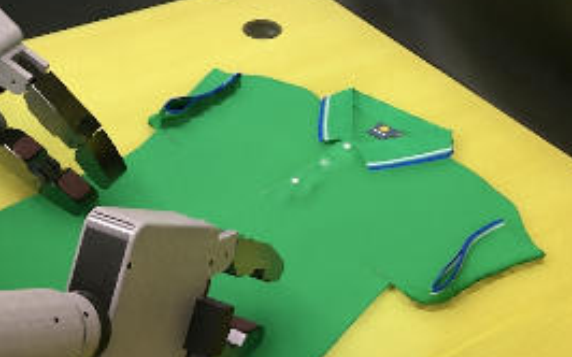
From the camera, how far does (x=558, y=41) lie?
115.3 centimetres

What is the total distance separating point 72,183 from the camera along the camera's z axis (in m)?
0.966

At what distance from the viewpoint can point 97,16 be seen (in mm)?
1606

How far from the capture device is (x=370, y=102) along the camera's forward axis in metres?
1.166

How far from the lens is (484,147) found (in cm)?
111.1

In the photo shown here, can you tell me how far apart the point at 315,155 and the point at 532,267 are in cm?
28.9

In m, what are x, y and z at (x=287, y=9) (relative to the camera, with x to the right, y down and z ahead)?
(0.002, -0.258, 1.386)

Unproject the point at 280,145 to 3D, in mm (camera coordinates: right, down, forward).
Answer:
(-7, -40, 1090)

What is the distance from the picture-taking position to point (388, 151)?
1074 millimetres

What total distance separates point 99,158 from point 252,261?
245 mm

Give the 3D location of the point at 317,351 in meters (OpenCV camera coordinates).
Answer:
(0.029, 0.162, 0.829)

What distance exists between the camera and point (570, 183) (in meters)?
1.058

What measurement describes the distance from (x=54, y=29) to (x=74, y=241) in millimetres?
750

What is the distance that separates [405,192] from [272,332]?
0.266 meters

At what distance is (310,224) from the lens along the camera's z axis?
0.972m

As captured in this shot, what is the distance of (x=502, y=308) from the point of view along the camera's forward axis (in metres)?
0.888

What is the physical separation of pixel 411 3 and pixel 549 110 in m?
0.344

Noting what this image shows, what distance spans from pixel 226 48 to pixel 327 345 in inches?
22.77
